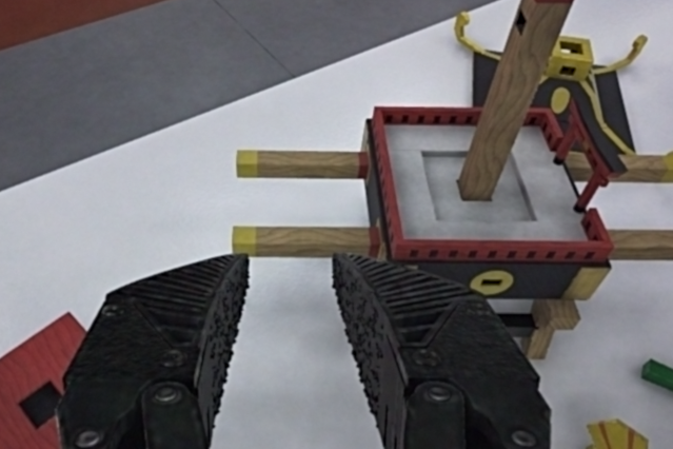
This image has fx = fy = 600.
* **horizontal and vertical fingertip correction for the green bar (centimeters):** 21.9 right and 12.3 down
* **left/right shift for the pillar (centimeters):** 10.8 right
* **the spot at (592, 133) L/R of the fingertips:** right
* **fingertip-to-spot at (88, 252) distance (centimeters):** 26.6
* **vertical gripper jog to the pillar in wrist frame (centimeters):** 2.9 up
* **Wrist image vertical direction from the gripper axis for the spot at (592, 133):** up
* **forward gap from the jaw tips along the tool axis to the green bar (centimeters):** 13.4
